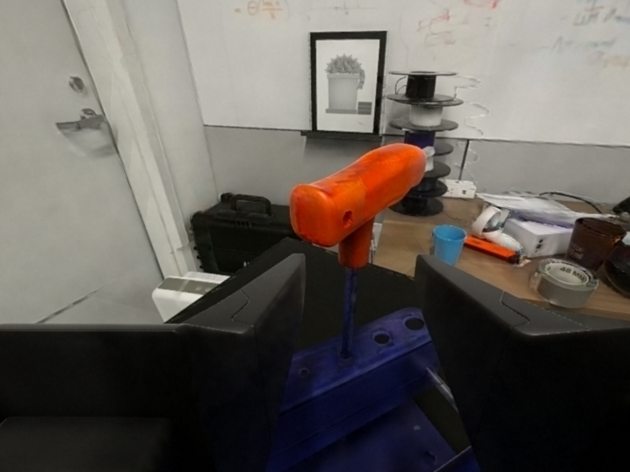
With respect to the gripper, is the spot at (x=406, y=339) located on the left or on the right?
right
What horizontal-and-vertical displacement aligns the gripper with the spot at (x=397, y=425)? Report lengths in centimetres.
right 3.2; down 13.6
What forward distance along the tool axis separates the fingertips from the spot at (x=249, y=280)? Report lengths in centimetres. Digits only.
18.7
The spot at (x=249, y=280): left or right of the hand?
left
Please tell me if, in the camera image, the end effector must shift up or down to be aimed at the spot at (x=249, y=280).
down
How far ahead of the fingertips, along the gripper's axis, is the spot at (x=397, y=425)? Report lengths in centimetres. Digits only.
3.4
How far ahead of your fingertips is the spot at (x=406, y=339), counting only the way the gripper faces? Report lengths in centimetres. Digits only.
2.5
